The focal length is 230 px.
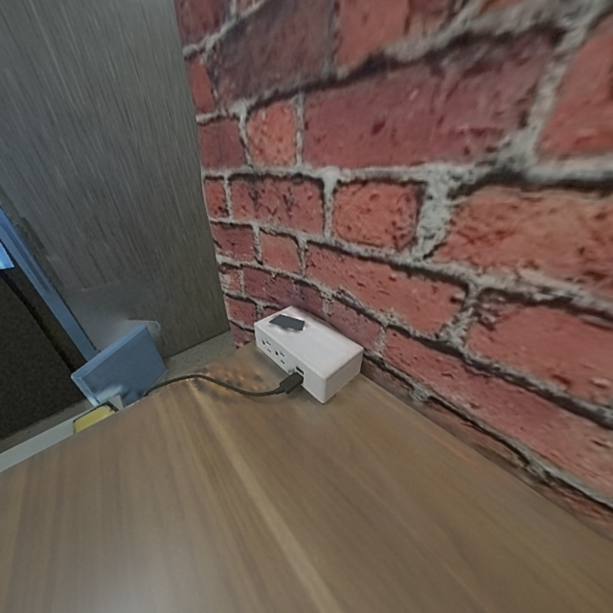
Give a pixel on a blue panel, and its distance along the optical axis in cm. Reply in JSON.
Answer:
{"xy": [124, 360], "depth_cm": 114.9}

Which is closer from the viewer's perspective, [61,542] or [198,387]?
[61,542]

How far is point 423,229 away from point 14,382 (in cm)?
168.9

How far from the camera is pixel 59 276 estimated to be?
1.049 meters

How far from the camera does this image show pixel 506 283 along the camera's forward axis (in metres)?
0.163

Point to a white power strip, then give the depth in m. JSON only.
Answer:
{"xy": [314, 345], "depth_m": 0.285}

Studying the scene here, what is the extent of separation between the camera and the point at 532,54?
119 millimetres

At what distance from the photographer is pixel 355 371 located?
0.958ft

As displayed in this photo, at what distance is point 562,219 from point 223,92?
0.370m

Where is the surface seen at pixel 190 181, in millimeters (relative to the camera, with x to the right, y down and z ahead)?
(-637, -684, 1262)

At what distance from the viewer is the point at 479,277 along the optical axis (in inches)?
6.85

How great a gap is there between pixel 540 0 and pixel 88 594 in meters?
0.424

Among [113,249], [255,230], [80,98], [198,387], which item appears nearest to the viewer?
[198,387]

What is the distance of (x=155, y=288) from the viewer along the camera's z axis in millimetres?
1345

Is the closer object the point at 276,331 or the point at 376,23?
the point at 376,23

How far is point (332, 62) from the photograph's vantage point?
0.625 ft

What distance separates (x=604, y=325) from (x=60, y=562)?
389mm

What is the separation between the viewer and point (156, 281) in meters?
1.333

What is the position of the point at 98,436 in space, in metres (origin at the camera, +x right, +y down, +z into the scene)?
(-0.215, 0.134, 0.238)
